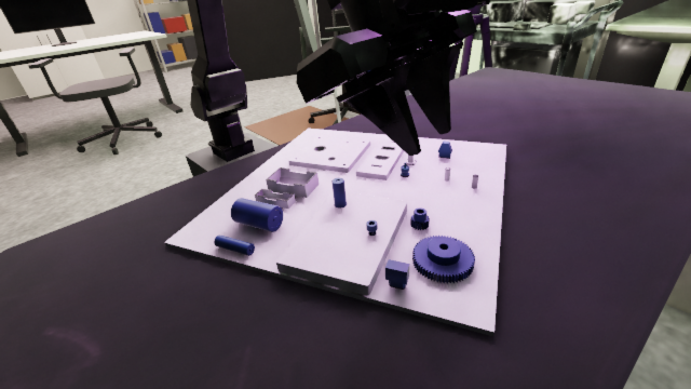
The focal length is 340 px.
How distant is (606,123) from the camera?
2.071 ft

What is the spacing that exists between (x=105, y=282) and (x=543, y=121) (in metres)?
0.755

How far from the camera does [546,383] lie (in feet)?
0.834

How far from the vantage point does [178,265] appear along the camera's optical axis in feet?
1.308

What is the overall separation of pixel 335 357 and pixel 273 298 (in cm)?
9.2

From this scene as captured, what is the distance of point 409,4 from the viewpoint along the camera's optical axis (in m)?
0.238

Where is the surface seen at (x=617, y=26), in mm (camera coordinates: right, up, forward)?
(1238, 765, 1549)

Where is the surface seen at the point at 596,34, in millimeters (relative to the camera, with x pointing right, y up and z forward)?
(1241, 793, 1681)

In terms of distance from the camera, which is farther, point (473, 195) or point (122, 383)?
point (473, 195)

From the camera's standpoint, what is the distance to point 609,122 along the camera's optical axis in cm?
63.4

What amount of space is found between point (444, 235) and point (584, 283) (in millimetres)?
140

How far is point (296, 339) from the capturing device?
0.993ft

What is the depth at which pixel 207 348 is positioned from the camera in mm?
303

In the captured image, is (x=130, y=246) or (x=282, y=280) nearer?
(x=282, y=280)

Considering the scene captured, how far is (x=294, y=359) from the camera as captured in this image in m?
0.287

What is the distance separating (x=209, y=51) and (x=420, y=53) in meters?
0.360

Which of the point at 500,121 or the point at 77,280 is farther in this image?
the point at 500,121
